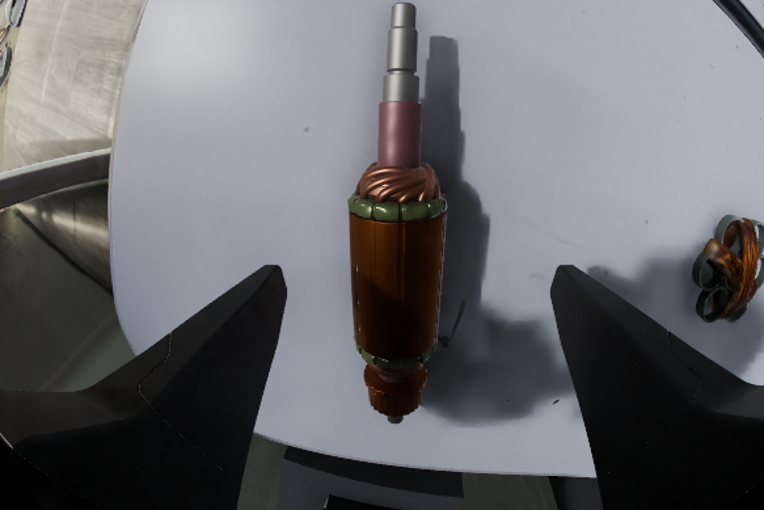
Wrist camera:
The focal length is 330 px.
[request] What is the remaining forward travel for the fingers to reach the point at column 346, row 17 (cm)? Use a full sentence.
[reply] Along where the gripper points, the separation between its tips and the point at column 346, row 17 is 6.3 cm.
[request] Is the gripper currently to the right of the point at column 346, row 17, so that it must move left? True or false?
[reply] true
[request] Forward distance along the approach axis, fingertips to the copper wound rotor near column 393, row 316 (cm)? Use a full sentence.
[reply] The gripper's remaining advance to be level with the copper wound rotor near column 393, row 316 is 0.7 cm.
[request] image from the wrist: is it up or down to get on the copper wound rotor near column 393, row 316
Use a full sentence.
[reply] Per the wrist feed, pointing the jaws at the copper wound rotor near column 393, row 316 needs a move down.
